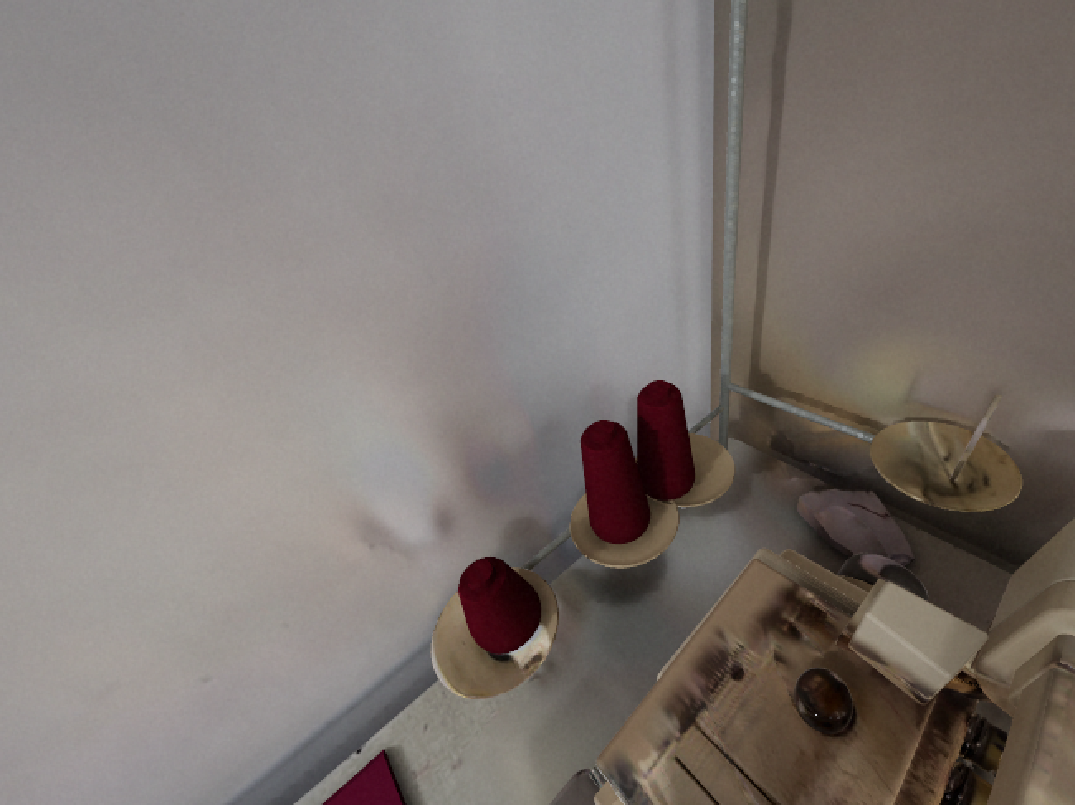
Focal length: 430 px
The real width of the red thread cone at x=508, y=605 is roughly 5.5 centimeters.
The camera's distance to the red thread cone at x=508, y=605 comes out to 32.0 centimeters.
